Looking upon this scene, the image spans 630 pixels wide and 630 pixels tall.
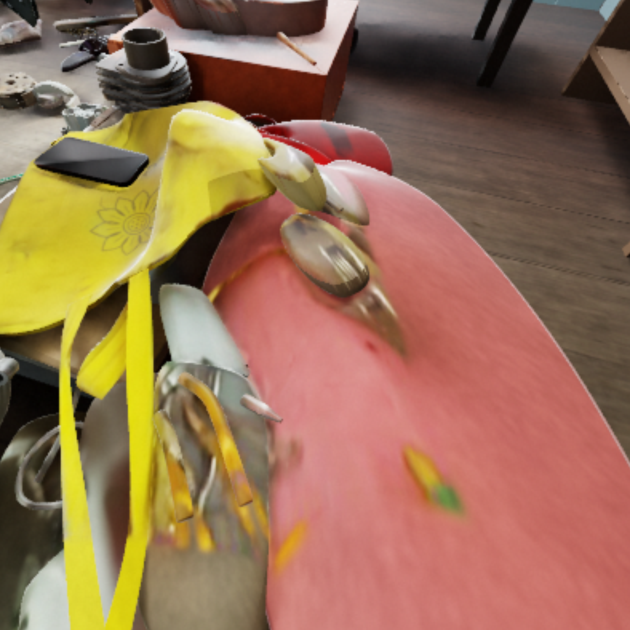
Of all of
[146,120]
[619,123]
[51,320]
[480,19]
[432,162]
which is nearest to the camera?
[51,320]

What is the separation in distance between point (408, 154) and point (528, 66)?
78.9 cm

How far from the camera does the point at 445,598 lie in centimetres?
25.2

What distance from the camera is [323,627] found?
0.808 feet

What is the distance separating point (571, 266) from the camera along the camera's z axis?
2.509 ft

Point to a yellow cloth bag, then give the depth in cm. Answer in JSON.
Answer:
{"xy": [85, 224], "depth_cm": 46.7}

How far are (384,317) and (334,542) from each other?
175mm

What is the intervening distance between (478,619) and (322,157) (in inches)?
21.05

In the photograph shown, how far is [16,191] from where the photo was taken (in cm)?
47.5

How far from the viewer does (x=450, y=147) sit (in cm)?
95.0

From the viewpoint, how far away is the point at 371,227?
39.6cm

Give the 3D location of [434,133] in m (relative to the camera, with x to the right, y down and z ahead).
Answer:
(0.308, -0.506, 0.980)

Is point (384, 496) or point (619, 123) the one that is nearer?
point (384, 496)

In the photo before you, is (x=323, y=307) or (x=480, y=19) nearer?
(x=323, y=307)

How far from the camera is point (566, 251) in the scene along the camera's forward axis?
786 mm

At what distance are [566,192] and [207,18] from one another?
0.89 metres

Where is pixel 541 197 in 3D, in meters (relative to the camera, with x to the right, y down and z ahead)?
(0.505, -0.285, 0.876)

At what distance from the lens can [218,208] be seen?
359mm
